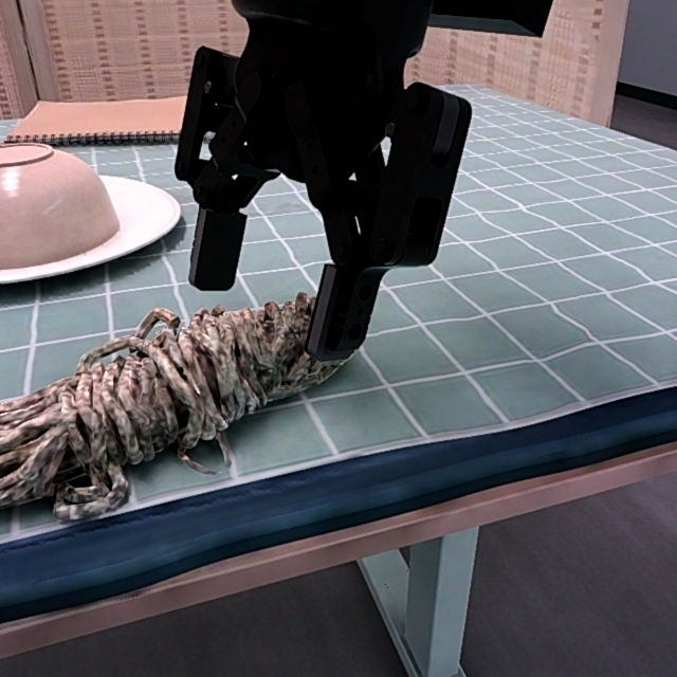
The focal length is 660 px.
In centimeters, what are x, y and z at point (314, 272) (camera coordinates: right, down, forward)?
(-1.5, -4.1, 40.9)

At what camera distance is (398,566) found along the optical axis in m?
1.105

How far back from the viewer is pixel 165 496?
24.1 cm

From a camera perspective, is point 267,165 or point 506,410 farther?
point 506,410

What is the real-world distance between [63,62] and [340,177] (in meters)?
0.946

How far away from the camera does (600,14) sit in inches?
36.28

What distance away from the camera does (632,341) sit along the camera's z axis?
1.106ft

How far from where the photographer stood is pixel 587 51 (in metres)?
0.949

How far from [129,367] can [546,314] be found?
22.4 cm

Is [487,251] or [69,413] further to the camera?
[487,251]

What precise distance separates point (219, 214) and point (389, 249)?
10.8 centimetres

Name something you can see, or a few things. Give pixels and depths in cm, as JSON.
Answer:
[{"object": "brown spiral notebook", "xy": [106, 127], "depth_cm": 70.0}, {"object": "white plate", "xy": [152, 222], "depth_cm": 45.8}]

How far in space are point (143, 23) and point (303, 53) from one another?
911mm

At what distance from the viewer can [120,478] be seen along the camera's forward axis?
9.42 inches

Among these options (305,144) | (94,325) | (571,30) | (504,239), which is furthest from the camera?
(571,30)

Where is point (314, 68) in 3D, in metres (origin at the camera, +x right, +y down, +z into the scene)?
(-0.009, -0.100, 0.243)

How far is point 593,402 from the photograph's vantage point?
29.2cm

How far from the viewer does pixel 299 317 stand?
11.57 inches
